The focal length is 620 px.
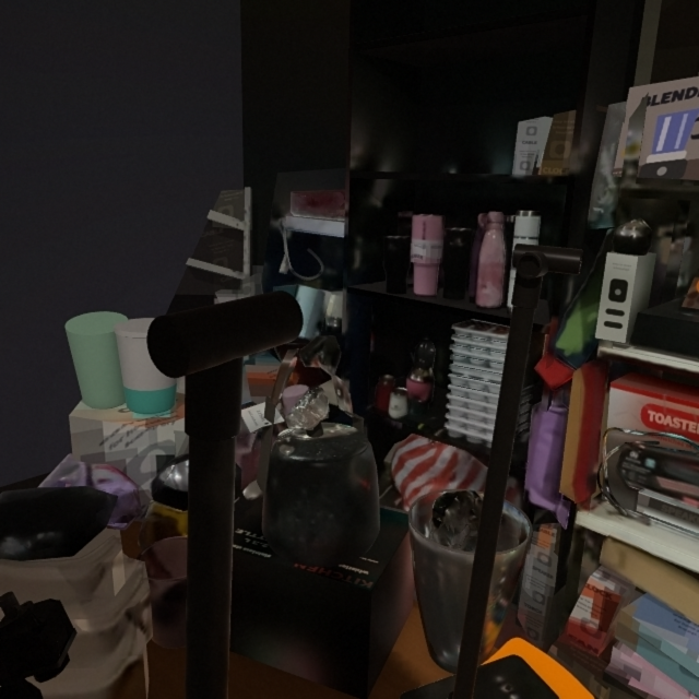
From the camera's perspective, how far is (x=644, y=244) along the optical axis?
133.2 centimetres

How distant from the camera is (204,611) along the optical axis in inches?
7.11

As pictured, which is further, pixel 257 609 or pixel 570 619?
pixel 570 619

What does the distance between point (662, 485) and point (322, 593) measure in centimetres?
107.5

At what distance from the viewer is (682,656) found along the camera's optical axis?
1284mm

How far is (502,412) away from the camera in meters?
0.38

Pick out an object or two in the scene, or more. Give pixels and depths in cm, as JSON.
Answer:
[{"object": "green tumbler", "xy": [101, 344], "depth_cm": 91.7}, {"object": "dark grey kettle", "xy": [298, 494], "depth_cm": 61.5}, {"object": "black tumbler", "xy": [450, 256], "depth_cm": 180.9}, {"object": "blender box", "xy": [672, 127], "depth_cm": 126.7}]

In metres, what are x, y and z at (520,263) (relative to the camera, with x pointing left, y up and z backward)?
(-0.097, 0.049, -0.352)

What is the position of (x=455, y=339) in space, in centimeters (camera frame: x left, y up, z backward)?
(-30.5, 3.0, -177.4)

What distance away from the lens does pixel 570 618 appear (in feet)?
5.09

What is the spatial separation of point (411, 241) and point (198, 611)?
180.6cm

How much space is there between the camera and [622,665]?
142.0 centimetres

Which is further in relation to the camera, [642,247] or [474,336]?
[474,336]

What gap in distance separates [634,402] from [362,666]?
42.67 inches

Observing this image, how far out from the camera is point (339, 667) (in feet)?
2.10

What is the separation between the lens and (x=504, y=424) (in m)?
0.38

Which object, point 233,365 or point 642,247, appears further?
point 642,247

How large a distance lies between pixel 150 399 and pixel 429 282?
1098 mm
